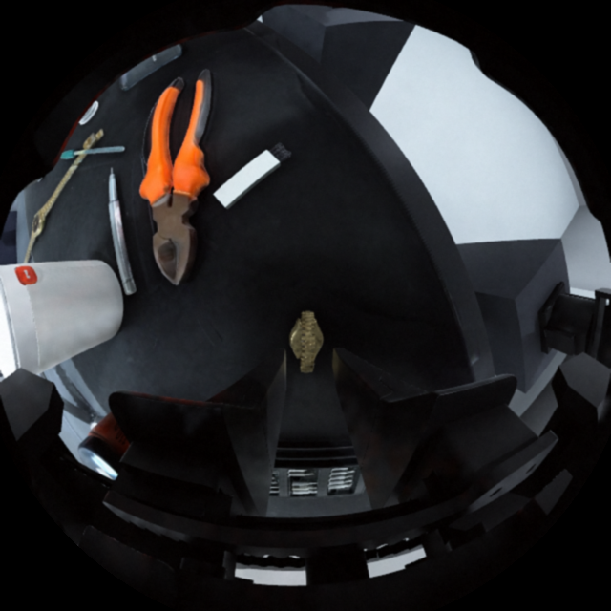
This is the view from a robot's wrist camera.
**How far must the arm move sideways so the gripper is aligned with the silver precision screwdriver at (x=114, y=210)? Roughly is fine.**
Left by 14 cm

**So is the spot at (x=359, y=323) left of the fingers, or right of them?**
Right

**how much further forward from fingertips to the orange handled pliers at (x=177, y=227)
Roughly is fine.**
Roughly 3 cm

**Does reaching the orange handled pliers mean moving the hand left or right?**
Left

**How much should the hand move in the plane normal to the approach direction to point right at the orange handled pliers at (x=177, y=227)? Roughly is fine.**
Left by 8 cm; up by 7 cm

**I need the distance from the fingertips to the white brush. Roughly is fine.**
Roughly 11 cm

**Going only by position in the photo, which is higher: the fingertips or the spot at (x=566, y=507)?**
The fingertips

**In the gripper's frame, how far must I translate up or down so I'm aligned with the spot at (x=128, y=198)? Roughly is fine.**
Up by 10 cm

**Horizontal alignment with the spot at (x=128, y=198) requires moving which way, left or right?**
Left

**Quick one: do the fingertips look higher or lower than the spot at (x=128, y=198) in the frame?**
Lower

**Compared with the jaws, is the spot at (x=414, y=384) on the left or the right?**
Right

